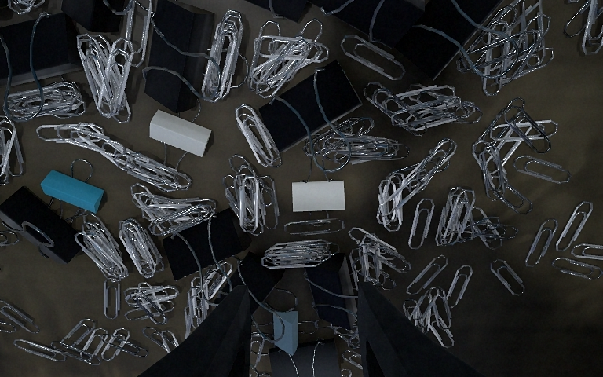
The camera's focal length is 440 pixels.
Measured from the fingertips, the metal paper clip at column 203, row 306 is 8.7 cm away.
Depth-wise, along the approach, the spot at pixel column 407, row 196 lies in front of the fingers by 5.5 cm.
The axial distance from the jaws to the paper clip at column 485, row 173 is 5.7 cm.
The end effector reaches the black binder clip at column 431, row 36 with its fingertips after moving 4.1 cm to the right, 6.0 cm up and 5.4 cm forward.
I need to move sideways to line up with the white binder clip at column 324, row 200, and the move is 0.9 cm to the right.
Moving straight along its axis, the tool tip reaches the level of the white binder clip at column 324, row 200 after 5.6 cm.
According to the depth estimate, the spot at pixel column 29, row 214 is 16.6 cm from the camera.
